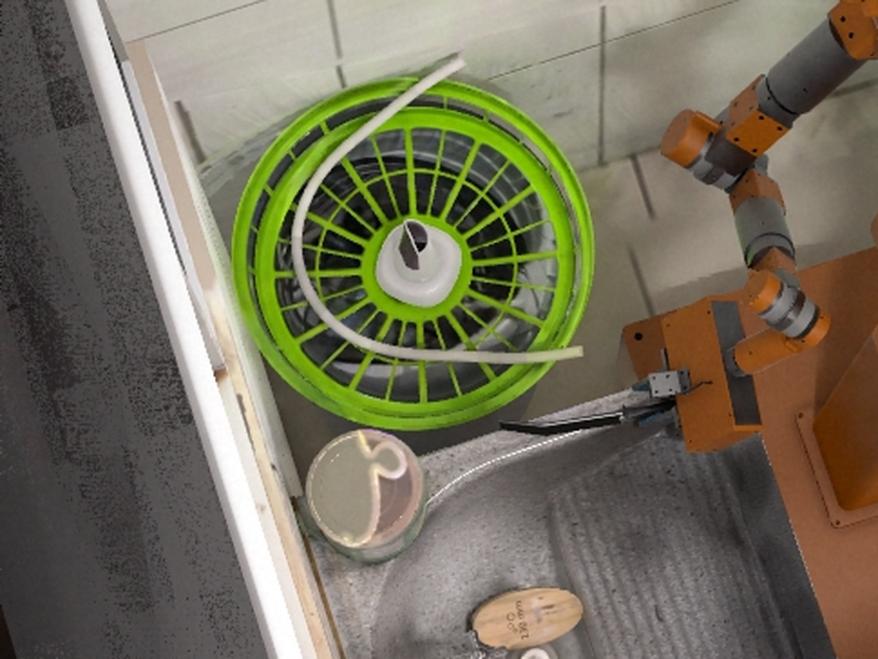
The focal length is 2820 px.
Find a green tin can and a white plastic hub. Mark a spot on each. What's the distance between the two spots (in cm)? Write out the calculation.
Green tin can: pixel (359, 509), depth ≈ 312.2 cm
White plastic hub: pixel (402, 283), depth ≈ 357.7 cm
Gap in the image plane ≈ 27.5 cm
Depth gap = 357.7 − 312.2 = 45.5 cm
Distance = √(gap in the image plane² + depth gap²) = √(27.5² + 45.5²) = 53.2 cm
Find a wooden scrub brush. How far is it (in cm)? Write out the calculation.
Position in the image: (545, 620)
Edges: (519, 588), (533, 646)
Apparent size = √((533 − 519)² + (646 − 588)²) = 60 px
Real size ≈ 7.2 cm
Depth = focal length × real size / apparent size = 2820 × 7.2 / 60 = 338.4 cm
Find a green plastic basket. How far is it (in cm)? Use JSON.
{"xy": [553, 337], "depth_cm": 356.4}
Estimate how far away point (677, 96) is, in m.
4.152
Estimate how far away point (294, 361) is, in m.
3.561
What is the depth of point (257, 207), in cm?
361.8
